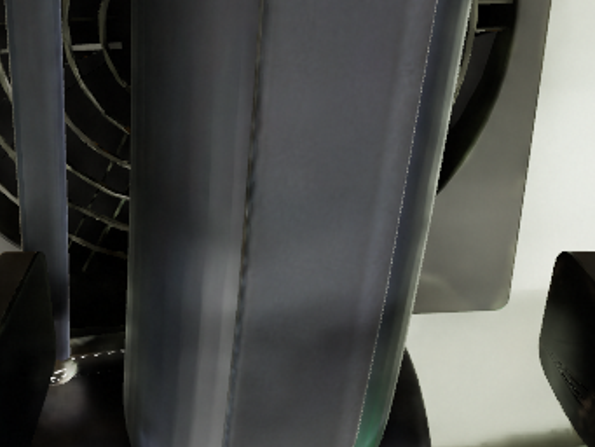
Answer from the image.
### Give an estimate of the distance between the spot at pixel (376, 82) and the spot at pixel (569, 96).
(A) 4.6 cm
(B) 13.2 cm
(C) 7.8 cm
C

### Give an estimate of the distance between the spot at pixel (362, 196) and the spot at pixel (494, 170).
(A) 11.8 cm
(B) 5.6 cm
B

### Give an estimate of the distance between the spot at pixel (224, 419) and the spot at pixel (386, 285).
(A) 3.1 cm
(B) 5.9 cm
A

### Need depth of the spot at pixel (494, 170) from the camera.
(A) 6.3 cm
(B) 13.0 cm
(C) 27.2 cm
B

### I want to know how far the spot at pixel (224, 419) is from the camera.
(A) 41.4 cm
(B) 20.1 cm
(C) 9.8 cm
C

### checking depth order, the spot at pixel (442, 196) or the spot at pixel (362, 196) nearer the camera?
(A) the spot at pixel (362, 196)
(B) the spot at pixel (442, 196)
A

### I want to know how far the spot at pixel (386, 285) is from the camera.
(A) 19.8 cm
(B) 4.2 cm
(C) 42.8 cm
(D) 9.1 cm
D

